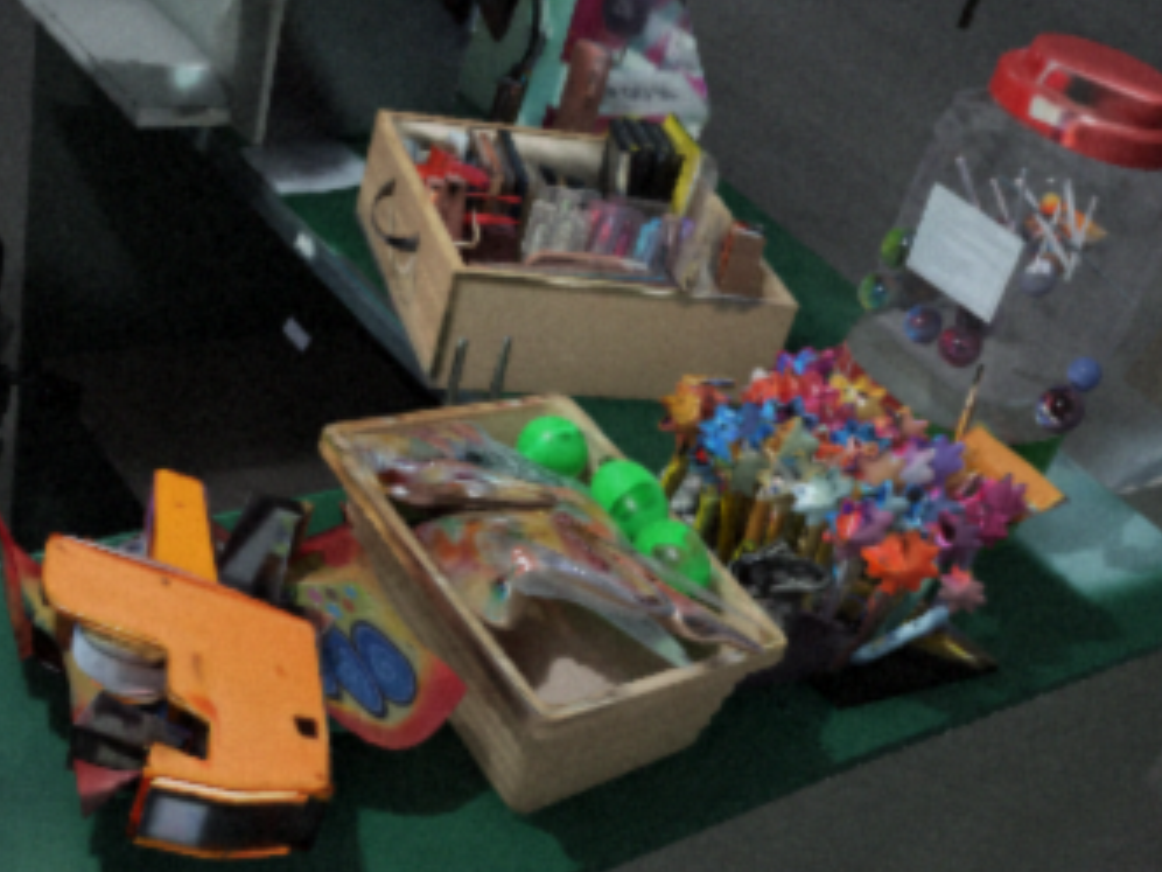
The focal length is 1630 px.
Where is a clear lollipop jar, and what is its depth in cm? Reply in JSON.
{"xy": [1016, 292], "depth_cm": 104.9}
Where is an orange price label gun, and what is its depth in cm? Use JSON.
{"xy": [257, 674], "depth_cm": 78.2}
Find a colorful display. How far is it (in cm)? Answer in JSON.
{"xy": [890, 677], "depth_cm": 104.4}
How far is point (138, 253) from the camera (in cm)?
192.5
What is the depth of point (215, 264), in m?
2.00
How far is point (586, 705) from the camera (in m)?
0.81
